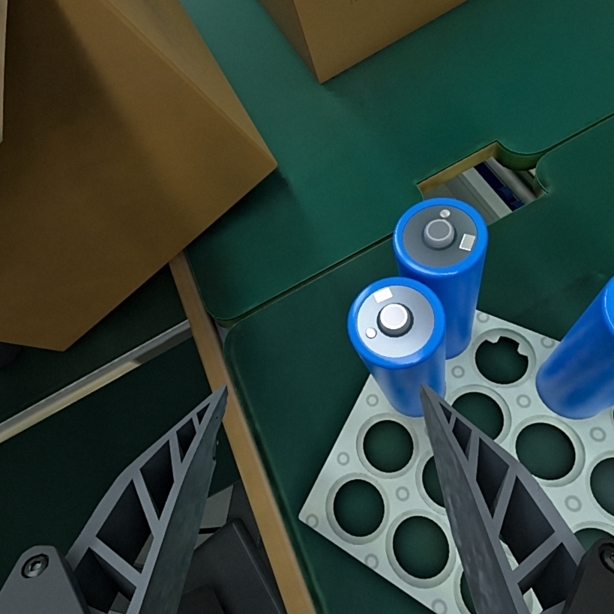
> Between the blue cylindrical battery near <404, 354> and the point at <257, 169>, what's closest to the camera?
blue cylindrical battery near <404, 354>
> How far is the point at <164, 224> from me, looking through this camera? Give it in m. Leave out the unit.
0.370
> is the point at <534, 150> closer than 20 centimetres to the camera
nope
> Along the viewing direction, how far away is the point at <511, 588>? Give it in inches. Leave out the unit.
3.3
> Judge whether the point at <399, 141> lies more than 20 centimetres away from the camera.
yep
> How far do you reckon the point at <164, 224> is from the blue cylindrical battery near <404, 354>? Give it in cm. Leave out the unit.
26.9
